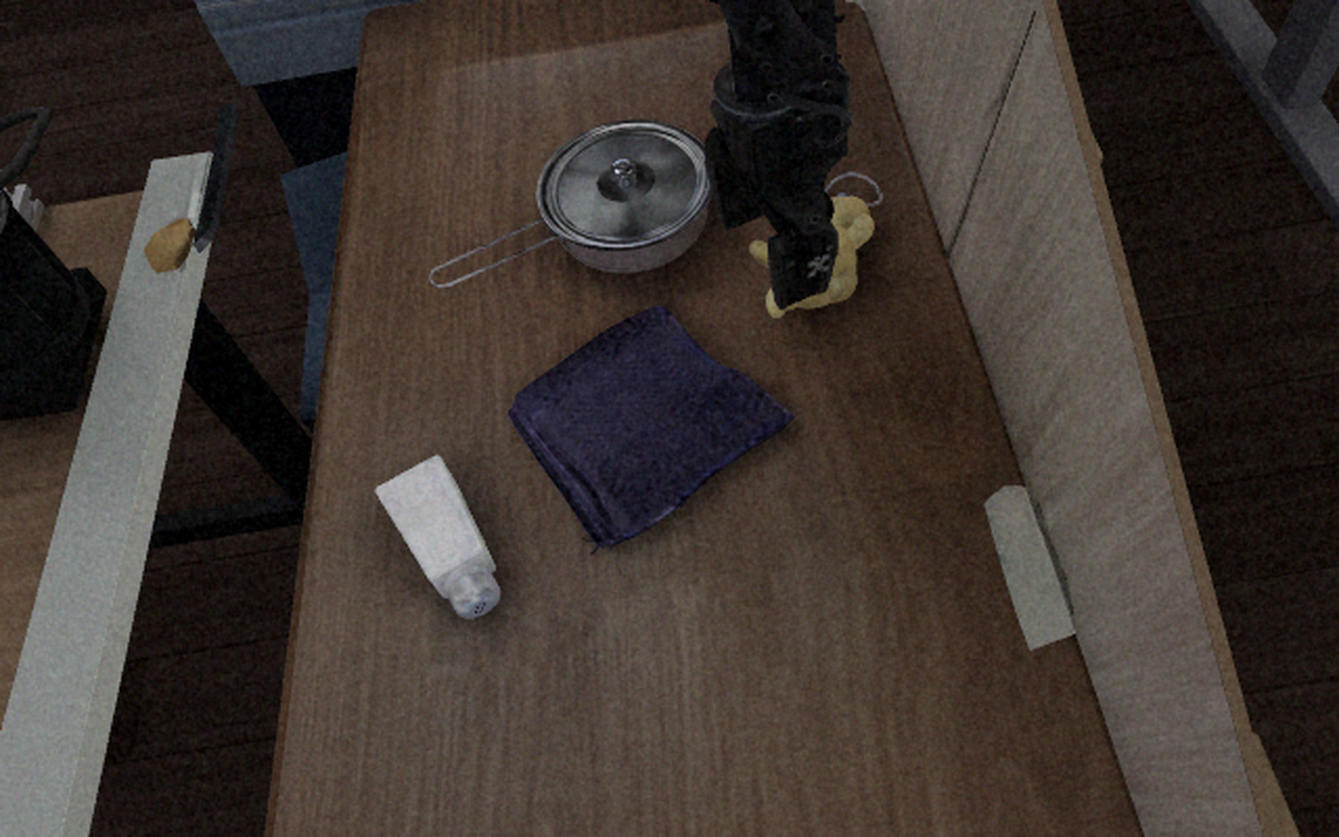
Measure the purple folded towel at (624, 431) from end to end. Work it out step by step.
True size ~ 10.4 cm
Endpoints: (552, 483), (719, 364)
Apparent size = sqrt((719 - 552)**2 + (483 - 364)**2) = 205 px
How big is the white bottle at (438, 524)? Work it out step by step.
True size ~ 7.7 cm
Endpoints: (406, 471), (489, 610)
Apparent size = sqrt((489 - 406)**2 + (610 - 471)**2) = 162 px
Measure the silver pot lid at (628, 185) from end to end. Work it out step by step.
True size ~ 9.0 cm
Endpoints: (548, 185), (706, 185)
Apparent size = 706 - 548 = 158 px
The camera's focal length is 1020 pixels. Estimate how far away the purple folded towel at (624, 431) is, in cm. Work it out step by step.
Depth = focal length * true size / apparent size = 1020 * 10.4 / 205 = 51.7 cm
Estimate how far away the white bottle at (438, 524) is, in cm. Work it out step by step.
Depth = focal length * true size / apparent size = 1020 * 7.7 / 162 = 48.5 cm
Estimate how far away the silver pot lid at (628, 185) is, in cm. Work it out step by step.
Depth = focal length * true size / apparent size = 1020 * 9.0 / 158 = 58.1 cm
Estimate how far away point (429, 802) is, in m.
0.432
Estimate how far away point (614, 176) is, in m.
0.575
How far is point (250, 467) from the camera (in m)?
1.365
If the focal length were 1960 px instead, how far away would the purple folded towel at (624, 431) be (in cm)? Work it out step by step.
Depth = focal length * true size / apparent size = 1960 * 10.4 / 205 = 99.4 cm
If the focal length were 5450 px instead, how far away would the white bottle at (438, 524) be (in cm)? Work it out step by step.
Depth = focal length * true size / apparent size = 5450 * 7.7 / 162 = 259.0 cm
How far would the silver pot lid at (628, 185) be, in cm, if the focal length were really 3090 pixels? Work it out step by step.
Depth = focal length * true size / apparent size = 3090 * 9.0 / 158 = 176.0 cm
